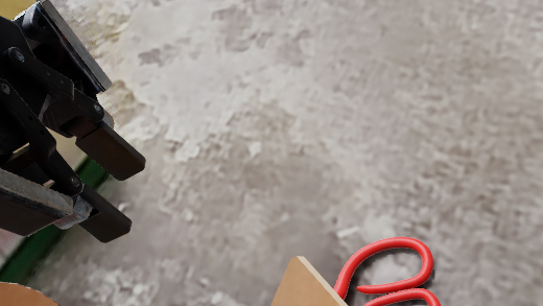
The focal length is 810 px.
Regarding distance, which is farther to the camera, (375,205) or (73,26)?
(73,26)

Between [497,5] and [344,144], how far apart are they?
0.687 feet

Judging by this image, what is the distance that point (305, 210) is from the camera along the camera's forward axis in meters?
0.718

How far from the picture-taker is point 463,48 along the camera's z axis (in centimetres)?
77.7

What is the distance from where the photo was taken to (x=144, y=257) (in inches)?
30.09

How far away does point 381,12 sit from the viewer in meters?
0.872

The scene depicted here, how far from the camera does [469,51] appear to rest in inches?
30.32

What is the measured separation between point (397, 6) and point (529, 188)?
0.304 meters

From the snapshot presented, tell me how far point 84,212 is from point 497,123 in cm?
40.6

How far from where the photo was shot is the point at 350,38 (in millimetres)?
864

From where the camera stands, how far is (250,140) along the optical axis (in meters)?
0.816

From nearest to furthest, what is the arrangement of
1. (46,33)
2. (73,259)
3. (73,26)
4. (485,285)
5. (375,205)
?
(46,33)
(485,285)
(375,205)
(73,259)
(73,26)

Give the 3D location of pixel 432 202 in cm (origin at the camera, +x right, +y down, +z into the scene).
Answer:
(13.2, 4.0, 66.5)

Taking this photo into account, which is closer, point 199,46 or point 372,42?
point 372,42

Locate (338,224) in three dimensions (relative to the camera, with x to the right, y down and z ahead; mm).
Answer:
(57, 61, 692)

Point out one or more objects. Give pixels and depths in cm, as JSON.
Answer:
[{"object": "red handled scissors", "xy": [375, 245], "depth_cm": 64.7}]

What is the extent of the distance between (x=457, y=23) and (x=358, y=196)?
0.730ft

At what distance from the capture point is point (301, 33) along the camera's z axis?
0.910m
